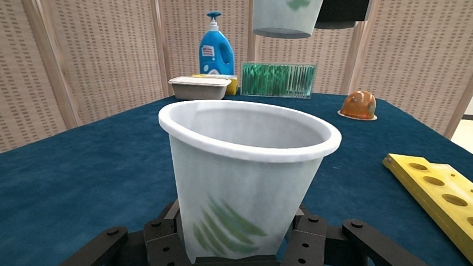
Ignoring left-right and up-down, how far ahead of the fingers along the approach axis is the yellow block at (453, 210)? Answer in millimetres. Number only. 34
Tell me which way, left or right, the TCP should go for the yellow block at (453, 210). right
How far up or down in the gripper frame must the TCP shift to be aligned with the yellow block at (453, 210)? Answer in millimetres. 20 down
